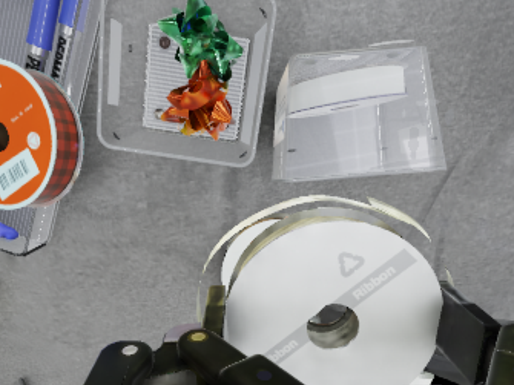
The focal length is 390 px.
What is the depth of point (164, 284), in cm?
36.2
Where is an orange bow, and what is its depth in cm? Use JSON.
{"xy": [192, 97], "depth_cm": 25.6}
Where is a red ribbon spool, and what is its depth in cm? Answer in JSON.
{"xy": [5, 118], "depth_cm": 26.2}
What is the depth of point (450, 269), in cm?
36.0
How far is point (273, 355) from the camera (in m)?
0.152
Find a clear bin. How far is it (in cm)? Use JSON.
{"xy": [321, 98], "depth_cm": 23.1}
